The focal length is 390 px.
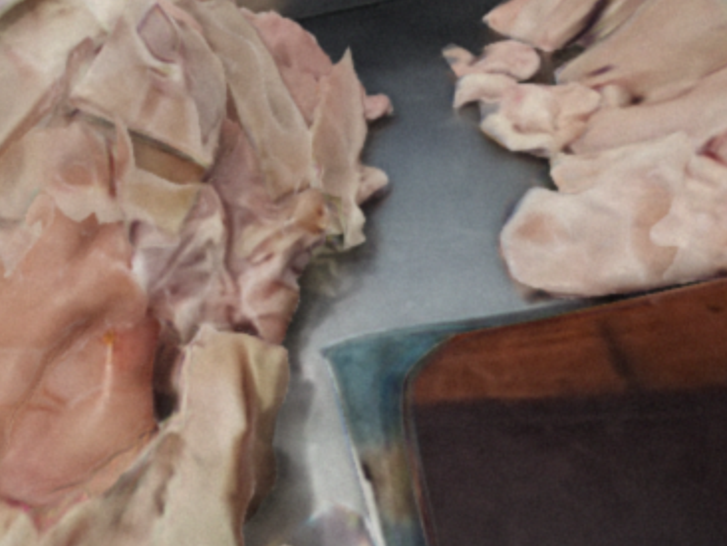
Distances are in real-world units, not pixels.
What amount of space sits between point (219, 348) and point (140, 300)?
47 mm

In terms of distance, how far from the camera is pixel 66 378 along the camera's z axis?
155mm

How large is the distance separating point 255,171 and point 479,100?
194 millimetres

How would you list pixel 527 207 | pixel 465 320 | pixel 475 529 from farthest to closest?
pixel 527 207
pixel 465 320
pixel 475 529

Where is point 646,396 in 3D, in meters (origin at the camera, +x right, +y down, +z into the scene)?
(0.108, 0.052, 0.171)

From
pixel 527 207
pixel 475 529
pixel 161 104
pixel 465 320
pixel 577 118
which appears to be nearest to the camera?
pixel 475 529

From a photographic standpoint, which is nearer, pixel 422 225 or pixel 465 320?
pixel 465 320

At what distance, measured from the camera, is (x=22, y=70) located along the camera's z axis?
150 mm

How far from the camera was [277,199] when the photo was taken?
0.706 feet

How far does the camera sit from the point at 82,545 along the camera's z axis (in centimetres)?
11.9

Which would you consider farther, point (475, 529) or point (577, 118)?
point (577, 118)

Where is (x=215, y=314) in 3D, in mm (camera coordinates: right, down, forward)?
(-79, 23, 190)

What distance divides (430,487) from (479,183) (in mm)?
196

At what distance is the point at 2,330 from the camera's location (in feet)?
0.52

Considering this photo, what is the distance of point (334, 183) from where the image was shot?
0.25 meters

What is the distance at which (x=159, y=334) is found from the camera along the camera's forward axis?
188 millimetres

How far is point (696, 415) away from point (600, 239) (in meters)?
0.10

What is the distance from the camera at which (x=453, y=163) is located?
28.9 centimetres

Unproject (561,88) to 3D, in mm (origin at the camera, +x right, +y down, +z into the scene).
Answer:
(126, -120, 310)

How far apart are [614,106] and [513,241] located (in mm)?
114

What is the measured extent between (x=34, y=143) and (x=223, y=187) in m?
0.08

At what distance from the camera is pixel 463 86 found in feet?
1.04

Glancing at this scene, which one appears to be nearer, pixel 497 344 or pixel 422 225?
pixel 497 344
